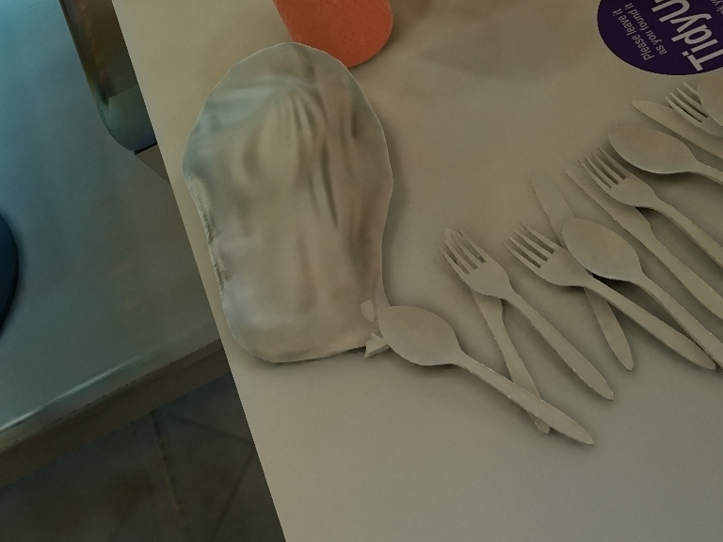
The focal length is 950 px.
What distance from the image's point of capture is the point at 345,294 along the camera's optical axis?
23.74 inches

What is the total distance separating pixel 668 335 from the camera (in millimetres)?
555

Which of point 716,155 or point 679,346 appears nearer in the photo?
point 679,346

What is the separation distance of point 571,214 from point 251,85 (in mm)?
236

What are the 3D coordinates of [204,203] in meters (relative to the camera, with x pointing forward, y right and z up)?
(0.647, -0.106, 0.046)

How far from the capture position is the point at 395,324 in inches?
23.79

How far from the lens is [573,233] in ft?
1.980

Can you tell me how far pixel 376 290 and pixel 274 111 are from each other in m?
0.137

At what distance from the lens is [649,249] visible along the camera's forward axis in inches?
23.26

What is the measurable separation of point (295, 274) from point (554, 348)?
169 millimetres

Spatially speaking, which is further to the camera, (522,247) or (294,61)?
(294,61)

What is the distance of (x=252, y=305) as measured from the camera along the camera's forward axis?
1.967 ft

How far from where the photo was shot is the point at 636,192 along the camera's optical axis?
612 millimetres

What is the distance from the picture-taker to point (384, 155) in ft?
2.126

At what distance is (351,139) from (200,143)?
103 mm

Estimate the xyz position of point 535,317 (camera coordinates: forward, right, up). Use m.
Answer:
(0.575, 0.105, -0.028)

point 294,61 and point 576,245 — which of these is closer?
point 576,245
